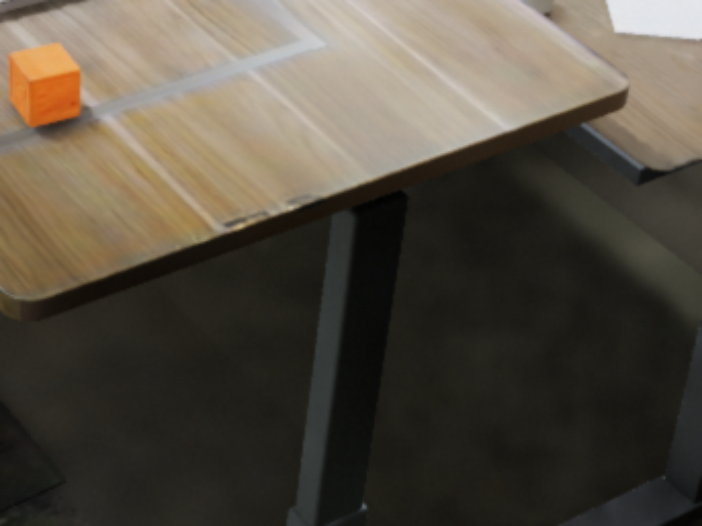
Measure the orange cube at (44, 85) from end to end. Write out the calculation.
True size ≈ 7.6 cm
Endpoints: (36, 47), (53, 122)
Apparent size = √((53 - 36)² + (122 - 47)²) = 77 px
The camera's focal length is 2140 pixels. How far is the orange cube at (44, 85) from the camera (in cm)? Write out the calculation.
Distance from the camera = focal length × true size / apparent size = 2140 × 7.6 / 77 = 211.2 cm
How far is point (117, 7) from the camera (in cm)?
230.2
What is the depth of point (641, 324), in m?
3.271
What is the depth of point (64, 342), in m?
3.175
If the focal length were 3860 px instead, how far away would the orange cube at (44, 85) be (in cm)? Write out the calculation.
Distance from the camera = focal length × true size / apparent size = 3860 × 7.6 / 77 = 381.0 cm
